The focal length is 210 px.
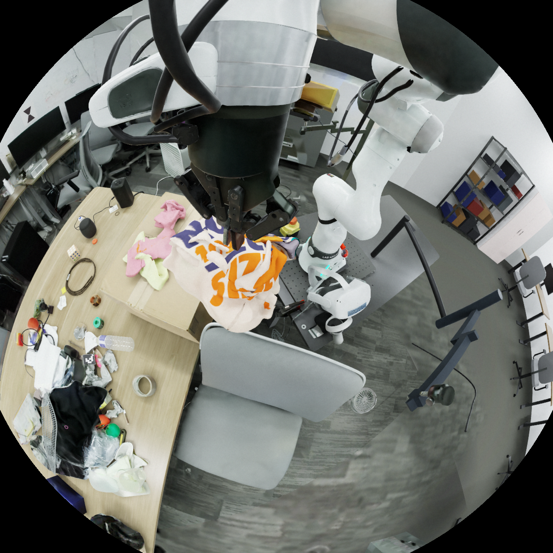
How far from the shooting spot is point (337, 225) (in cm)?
67.7

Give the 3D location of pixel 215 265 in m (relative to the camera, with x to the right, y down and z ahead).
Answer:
(-0.085, -0.016, 0.286)

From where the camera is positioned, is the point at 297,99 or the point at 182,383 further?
the point at 182,383

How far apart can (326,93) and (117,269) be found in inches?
28.42

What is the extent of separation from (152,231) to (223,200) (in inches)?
23.80

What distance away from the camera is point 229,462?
65.4 centimetres

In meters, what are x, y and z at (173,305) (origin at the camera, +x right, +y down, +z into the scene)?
(-0.290, 0.082, 0.544)

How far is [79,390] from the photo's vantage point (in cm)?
49.2

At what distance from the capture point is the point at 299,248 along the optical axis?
91.3 centimetres

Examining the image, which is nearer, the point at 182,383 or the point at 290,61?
the point at 290,61

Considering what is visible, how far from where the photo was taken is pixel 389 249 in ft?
3.567

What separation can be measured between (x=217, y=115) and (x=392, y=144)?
50.1cm

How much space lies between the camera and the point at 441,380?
297 mm

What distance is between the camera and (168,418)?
59.1 centimetres

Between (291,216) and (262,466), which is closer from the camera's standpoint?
(291,216)

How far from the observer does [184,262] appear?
28.8 centimetres

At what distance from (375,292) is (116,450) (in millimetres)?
1339
